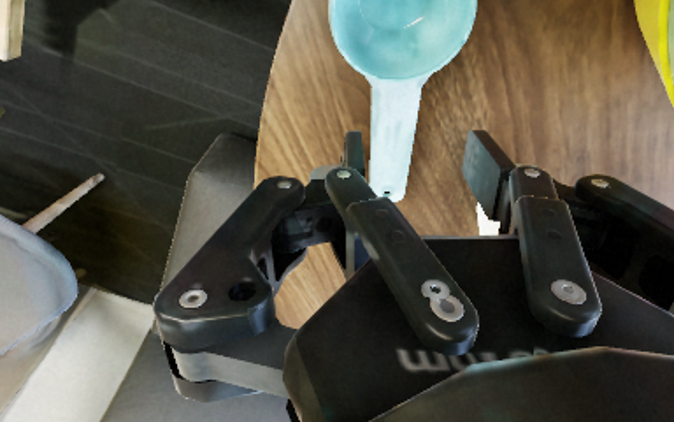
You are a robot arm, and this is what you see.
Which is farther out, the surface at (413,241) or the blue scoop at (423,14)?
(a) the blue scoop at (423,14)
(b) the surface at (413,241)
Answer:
a
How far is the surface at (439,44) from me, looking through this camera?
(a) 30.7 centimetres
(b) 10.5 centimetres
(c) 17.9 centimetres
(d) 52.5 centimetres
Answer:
c
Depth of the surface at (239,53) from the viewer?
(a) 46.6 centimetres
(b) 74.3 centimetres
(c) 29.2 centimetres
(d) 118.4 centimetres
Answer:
d
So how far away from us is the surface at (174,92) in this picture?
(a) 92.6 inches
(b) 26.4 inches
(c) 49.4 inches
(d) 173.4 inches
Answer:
c
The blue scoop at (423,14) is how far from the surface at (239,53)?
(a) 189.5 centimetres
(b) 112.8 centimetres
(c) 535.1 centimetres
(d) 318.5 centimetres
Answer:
b
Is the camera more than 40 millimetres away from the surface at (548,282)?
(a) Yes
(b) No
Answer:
a
